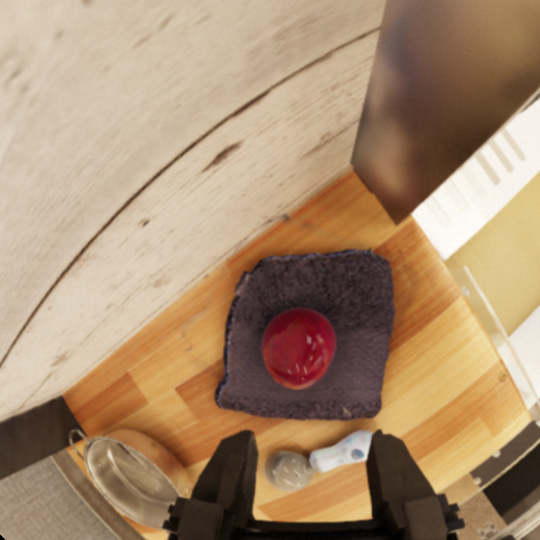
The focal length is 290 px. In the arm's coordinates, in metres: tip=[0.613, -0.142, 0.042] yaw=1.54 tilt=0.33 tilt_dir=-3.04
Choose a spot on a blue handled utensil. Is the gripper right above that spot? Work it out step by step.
Blue handled utensil: at (291, 469)
Going straight down, the gripper lands at: (316, 392)
Gap right in the image ≈ -0.015 m
Gap up in the image ≈ -0.058 m
Image right, in the arm's axes = (cos(yaw), sin(yaw)) = (cos(1.54), sin(1.54)) = (0.031, 1.000)
Image up, in the arm's axes = (-sin(yaw), cos(yaw)) = (-1.000, 0.031)
Move = gap right × image right + gap up × image up = -0.015 × (0.031, 1.000) + (-0.058) × (-1.000, 0.031) = (0.058, -0.017) m
Target = tip + move = (0.613, -0.142) + (0.058, -0.017) = (0.671, -0.159) m
Length of the move = √(0.058² + (-0.017)²) = 0.060 m
Lined up (within 0.02 m)? 0.060 ≥ 0.02, so no
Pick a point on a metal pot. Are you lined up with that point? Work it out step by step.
Metal pot: at (131, 455)
Going straight down, the gripper lands at: (316, 392)
Gap right in the image ≈ -0.157 m
Gap up in the image ≈ -0.092 m
Image right, in the arm's axes = (cos(yaw), sin(yaw)) = (cos(1.54), sin(1.54)) = (0.031, 1.000)
Image up, in the arm's axes = (-sin(yaw), cos(yaw)) = (-1.000, 0.031)
Move = gap right × image right + gap up × image up = -0.157 × (0.031, 1.000) + (-0.092) × (-1.000, 0.031) = (0.087, -0.160) m
Target = tip + move = (0.613, -0.142) + (0.087, -0.160) = (0.700, -0.302) m
Length of the move = √(0.087² + (-0.160)²) = 0.182 m
Lined up (within 0.02 m)? 0.182 ≥ 0.02, so no
